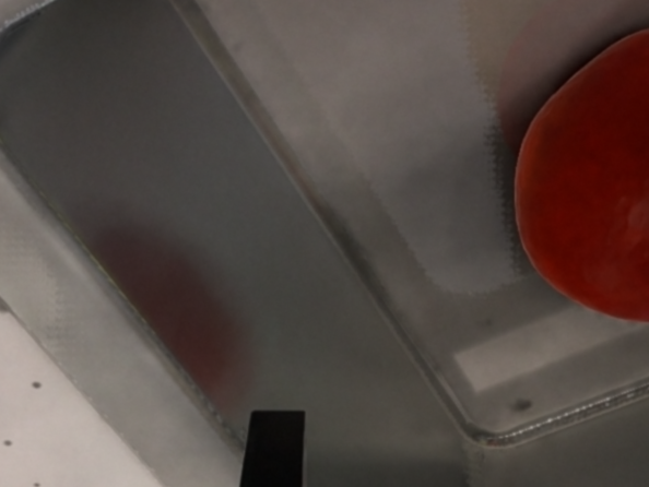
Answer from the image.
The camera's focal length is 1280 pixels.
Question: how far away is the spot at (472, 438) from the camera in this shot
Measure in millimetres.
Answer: 279 millimetres

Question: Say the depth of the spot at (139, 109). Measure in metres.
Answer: 0.199 metres

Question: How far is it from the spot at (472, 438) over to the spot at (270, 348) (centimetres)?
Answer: 8.3 centimetres

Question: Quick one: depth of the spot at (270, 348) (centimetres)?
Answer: 21.1 centimetres

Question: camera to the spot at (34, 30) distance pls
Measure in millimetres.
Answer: 175 millimetres

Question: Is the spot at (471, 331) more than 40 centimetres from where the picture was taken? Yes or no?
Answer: no

